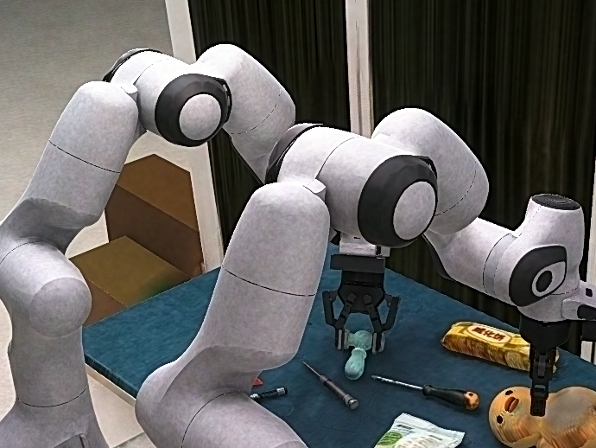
Input: Is the spot at pixel [195, 397] further away from the camera than the light blue toy hammer seen at [362, 339]?
Output: nope
Input: What's the z-distance of the spot at pixel [573, 425] from the camera (meters)?
Output: 1.74 m
Input: Depth reading at the spot at pixel [182, 92] (meters)?
Output: 1.61 m
Input: How far into the scene is the yellow biscuit pack seen at [499, 351], counting from the camera (meters)?
Output: 2.01 m
Input: The spot at pixel [221, 59] or the spot at pixel [338, 343]: which one is farther away from the camera?
Output: the spot at pixel [338, 343]
Input: I need to know which is nearer the camera, the black screwdriver seen at [461, 395] or the spot at pixel [355, 158].
Output: the spot at pixel [355, 158]
Input: How far does the camera sit from the spot at pixel [586, 295] (meters)?
Output: 1.69 m
